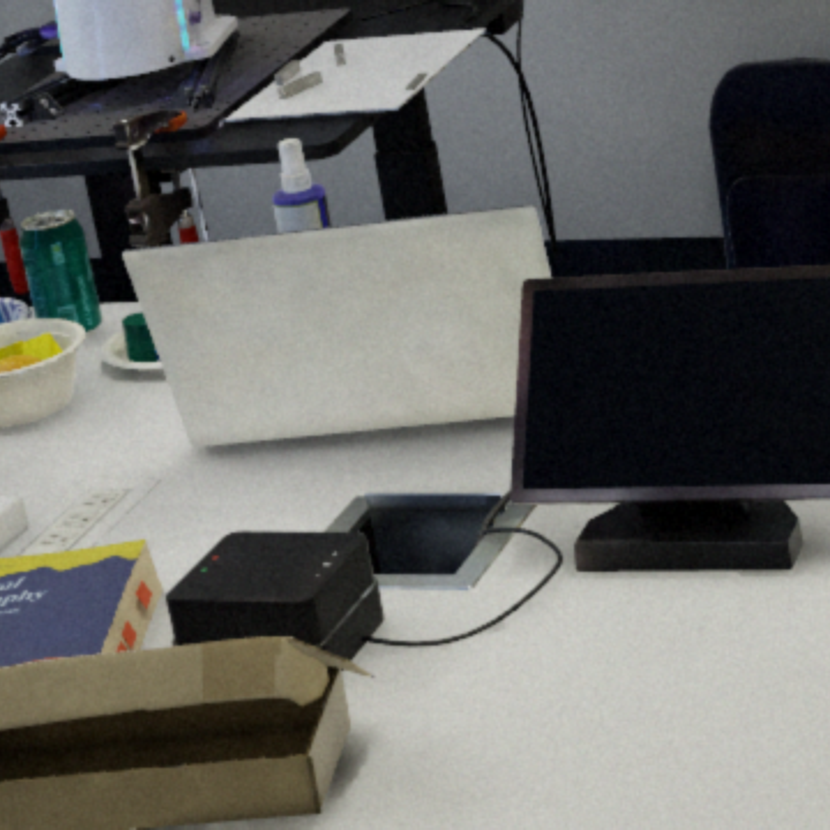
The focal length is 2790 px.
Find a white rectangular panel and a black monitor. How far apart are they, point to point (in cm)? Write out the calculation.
White rectangular panel: at (358, 307), depth: about 229.5 cm
Black monitor: at (702, 404), depth: about 203.9 cm
Offset in the image plane: about 26.8 cm
Depth offset = 229.5 - 203.9 = 25.6 cm
Straight-line distance = sqrt(offset in the image plane^2 + depth offset^2) = sqrt(26.8^2 + 25.6^2) = 37.1 cm
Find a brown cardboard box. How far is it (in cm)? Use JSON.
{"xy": [33, 750], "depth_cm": 193.2}
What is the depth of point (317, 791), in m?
1.78
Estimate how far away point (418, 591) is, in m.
2.08
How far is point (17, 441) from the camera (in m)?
2.53
